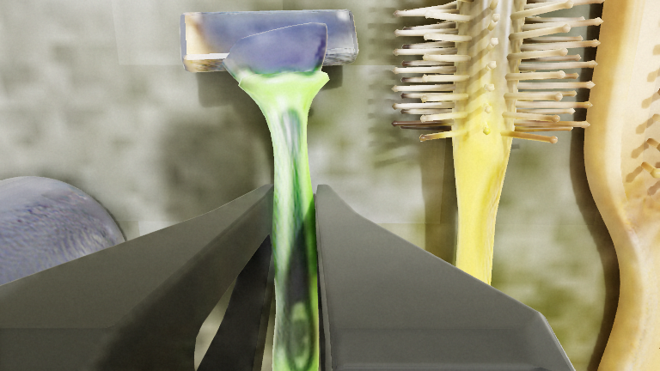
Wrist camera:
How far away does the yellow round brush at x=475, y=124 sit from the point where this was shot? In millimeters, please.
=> I'd say 94 mm.
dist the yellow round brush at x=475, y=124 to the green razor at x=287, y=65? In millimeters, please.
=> It comes to 44 mm.
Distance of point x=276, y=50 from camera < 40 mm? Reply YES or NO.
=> NO
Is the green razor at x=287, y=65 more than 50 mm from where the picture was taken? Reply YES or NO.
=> YES
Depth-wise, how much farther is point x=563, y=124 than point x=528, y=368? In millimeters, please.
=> Roughly 60 mm.
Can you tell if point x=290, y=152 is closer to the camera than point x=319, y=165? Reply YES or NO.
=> YES
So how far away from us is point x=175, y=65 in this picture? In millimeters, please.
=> I'd say 119 mm.
